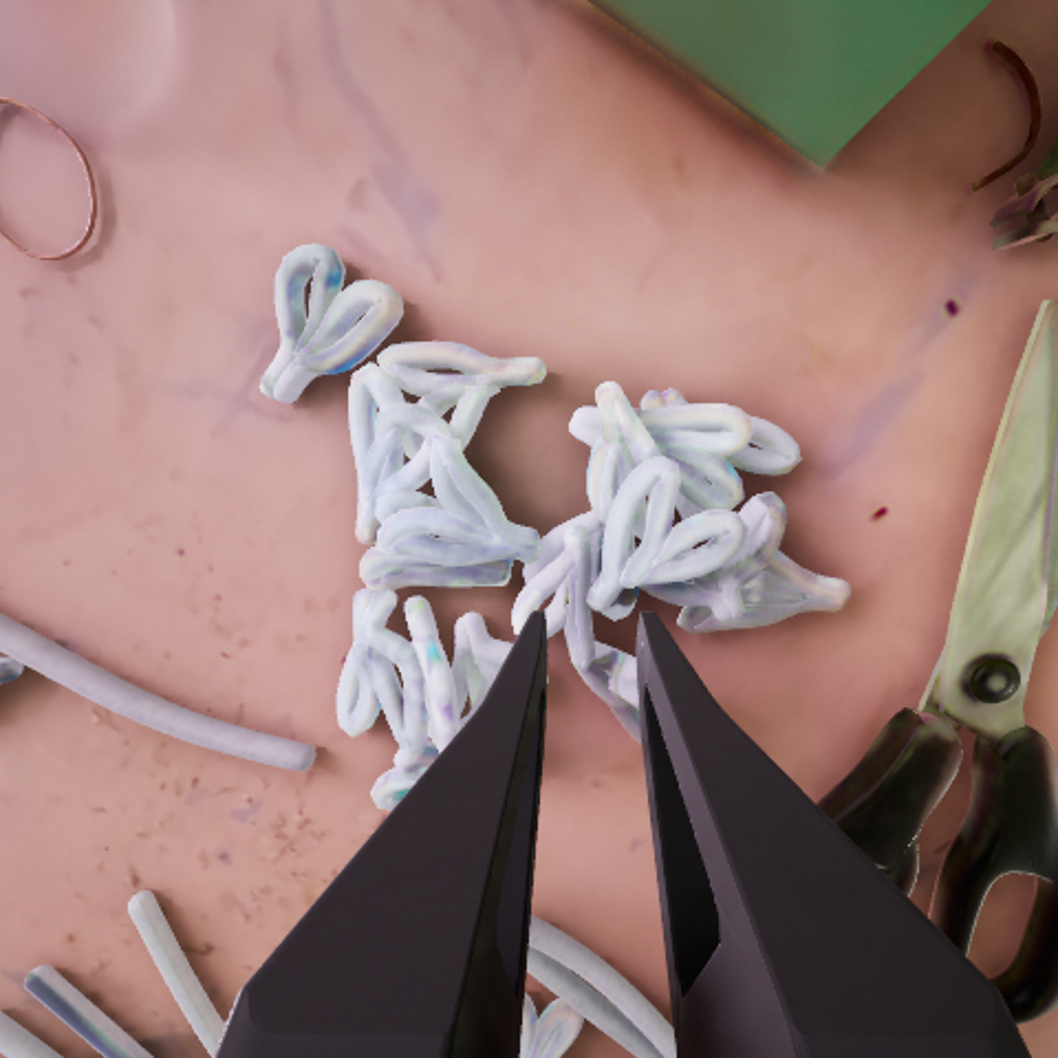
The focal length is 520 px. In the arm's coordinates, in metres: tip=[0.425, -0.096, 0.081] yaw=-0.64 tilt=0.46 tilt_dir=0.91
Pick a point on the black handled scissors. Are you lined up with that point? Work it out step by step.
Black handled scissors: pixel (1021, 501)
Going straight down, the gripper lands at: (589, 605)
Offset right in the image ≈ 0.108 m
Offset up in the image ≈ 0.026 m
Image right, in the arm's axes = (cos(yaw), sin(yaw)) = (cos(-0.64), sin(-0.64)) = (0.802, -0.597)
Image up, in the arm's axes = (-sin(yaw), cos(yaw)) = (0.597, 0.802)
Move = offset right × image right + offset up × image up = 0.108 × (0.802, -0.597) + 0.026 × (0.597, 0.802) = (0.102, -0.044) m
New position = tip + move = (0.425, -0.096) + (0.102, -0.044) = (0.527, -0.140) m
Distance to move = √(0.102² + (-0.044)²) = 0.111 m
Lined up (within 0.02 m)? 0.111 ≥ 0.02, so no
